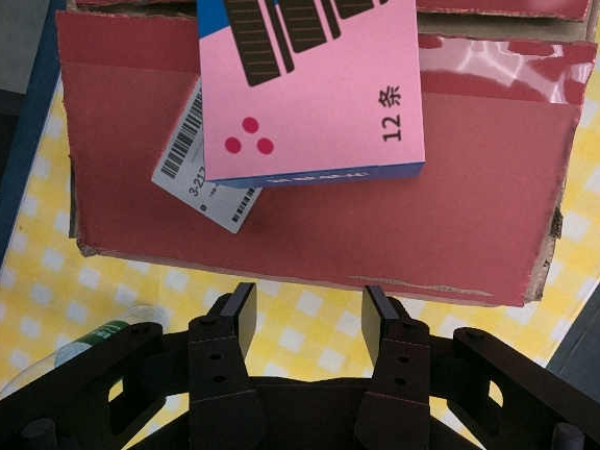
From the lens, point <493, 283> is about 223 mm away.
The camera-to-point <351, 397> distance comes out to 79 mm.
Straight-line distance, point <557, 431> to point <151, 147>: 243 mm.
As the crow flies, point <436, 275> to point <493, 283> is 35 mm.
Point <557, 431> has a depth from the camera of 67 mm.
